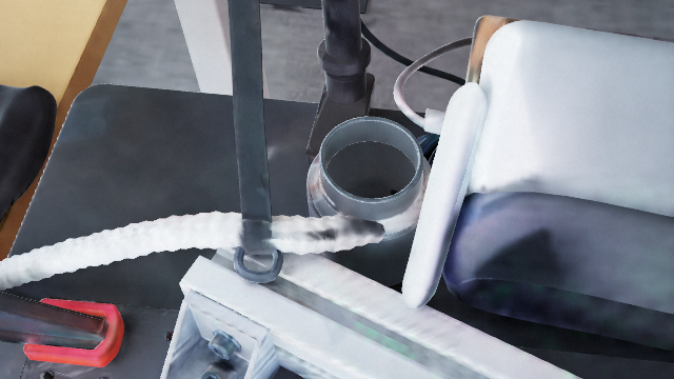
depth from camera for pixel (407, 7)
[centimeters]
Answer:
161.2
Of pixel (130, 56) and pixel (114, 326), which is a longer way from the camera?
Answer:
pixel (130, 56)
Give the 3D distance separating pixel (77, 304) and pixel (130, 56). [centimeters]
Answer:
125.5
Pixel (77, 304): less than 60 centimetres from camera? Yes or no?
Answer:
yes
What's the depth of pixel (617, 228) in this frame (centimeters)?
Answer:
32.7
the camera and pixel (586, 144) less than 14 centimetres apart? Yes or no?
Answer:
no
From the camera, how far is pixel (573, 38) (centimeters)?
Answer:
35.4
